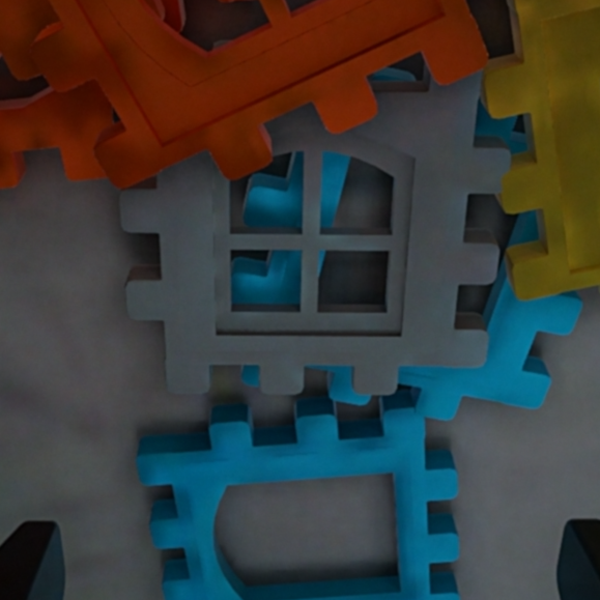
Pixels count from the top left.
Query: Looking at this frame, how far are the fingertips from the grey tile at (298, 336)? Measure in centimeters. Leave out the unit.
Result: 3.4
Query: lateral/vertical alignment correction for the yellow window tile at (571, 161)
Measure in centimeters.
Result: right 3.6, up 3.8
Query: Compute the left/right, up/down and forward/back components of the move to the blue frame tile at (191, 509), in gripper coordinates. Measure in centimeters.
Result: left 1.9, down 2.9, forward 3.8
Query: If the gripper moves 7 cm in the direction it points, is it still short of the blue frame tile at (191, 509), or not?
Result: No
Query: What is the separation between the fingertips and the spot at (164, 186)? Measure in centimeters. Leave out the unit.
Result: 5.2
